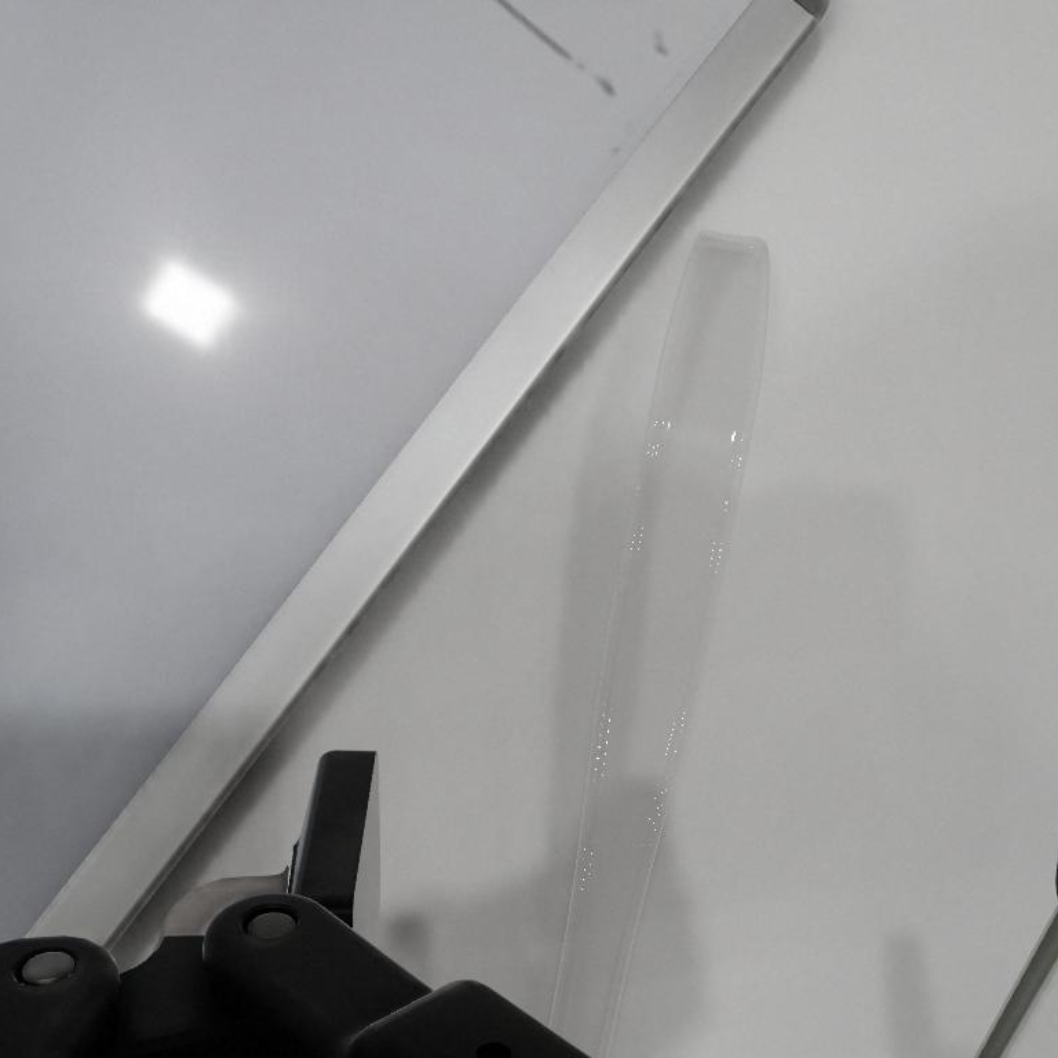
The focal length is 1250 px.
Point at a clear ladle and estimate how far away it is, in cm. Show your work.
Location: (613, 839)
Opposite edges: (607, 634), (707, 653)
Size in the image = √((707 − 607)² + (653 − 634)²) = 102 px
Real size ≈ 1.8 cm
Depth = focal length × real size / size in the image = 1250 × 1.8 / 102 = 22.1 cm
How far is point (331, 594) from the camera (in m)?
0.227
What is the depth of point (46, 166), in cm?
23.1
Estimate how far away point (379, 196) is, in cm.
23.8
